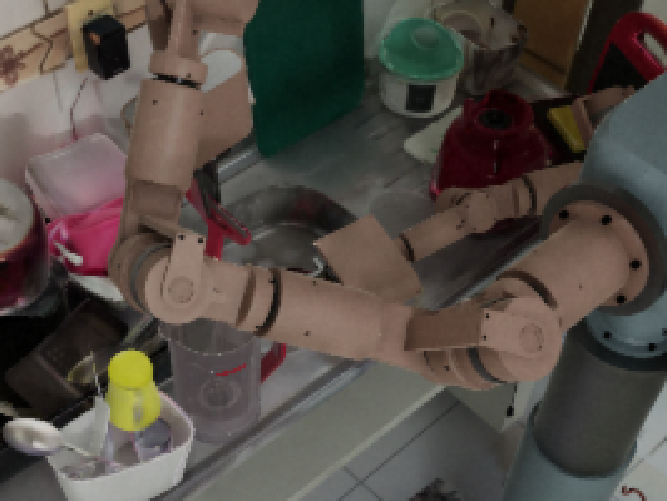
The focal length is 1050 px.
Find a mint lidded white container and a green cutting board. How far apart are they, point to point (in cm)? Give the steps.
Mint lidded white container: pixel (427, 91), depth ≈ 197.8 cm
Green cutting board: pixel (282, 66), depth ≈ 186.3 cm
Gap in the image plane ≈ 27.6 cm
Depth gap = 197.8 − 186.3 = 11.5 cm
Total distance = √(gap in the image plane² + depth gap²) = √(27.6² + 11.5²) = 29.9 cm
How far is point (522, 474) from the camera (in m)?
1.753
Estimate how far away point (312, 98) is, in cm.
195.8
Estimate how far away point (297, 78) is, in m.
1.904
